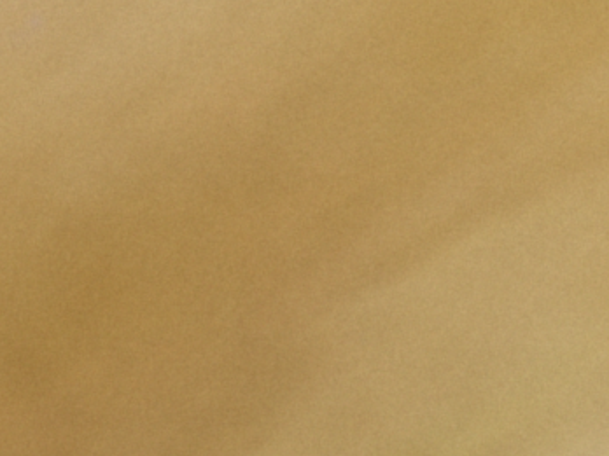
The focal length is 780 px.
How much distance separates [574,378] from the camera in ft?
0.38

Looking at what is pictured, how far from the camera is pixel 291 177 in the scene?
13.2cm

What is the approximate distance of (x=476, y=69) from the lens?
129 mm

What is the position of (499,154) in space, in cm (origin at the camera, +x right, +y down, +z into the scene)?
(3.2, -1.2, 12.6)

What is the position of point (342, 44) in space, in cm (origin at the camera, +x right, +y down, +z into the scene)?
(0.7, -2.9, 13.5)

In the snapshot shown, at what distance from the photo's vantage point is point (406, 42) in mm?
133

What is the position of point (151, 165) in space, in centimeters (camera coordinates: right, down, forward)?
(-2.3, -0.9, 13.7)

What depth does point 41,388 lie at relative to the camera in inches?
5.26

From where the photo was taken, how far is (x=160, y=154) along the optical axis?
137mm

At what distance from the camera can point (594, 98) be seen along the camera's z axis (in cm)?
12.4

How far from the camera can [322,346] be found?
0.13 meters

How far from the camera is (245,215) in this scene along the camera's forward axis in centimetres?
13.2
